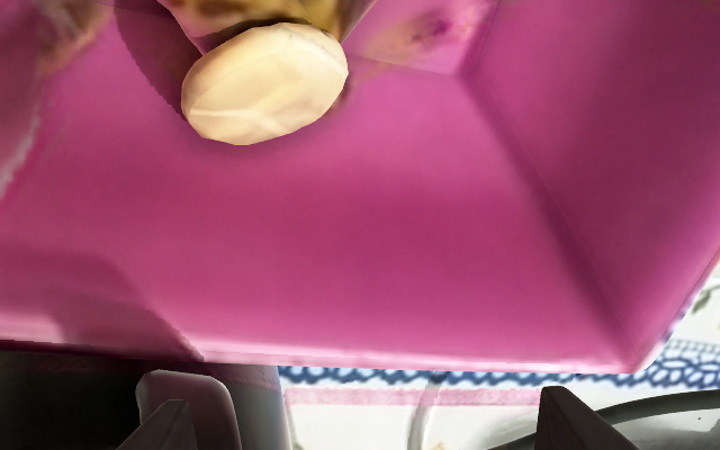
<question>How far is the spot at column 160, row 367 from the power cord @ column 648, row 405, in mm?</question>
<answer>160 millimeters</answer>
<question>Measure the straight-line distance from the spot at column 585, row 149 to the biscuit @ column 251, row 68. I need it in mm.</question>
<answer>106 millimeters</answer>
<question>Tell me the distance between the spot at column 248, row 213 and the spot at column 345, row 234. I need it in mm.</question>
<answer>28 millimeters</answer>
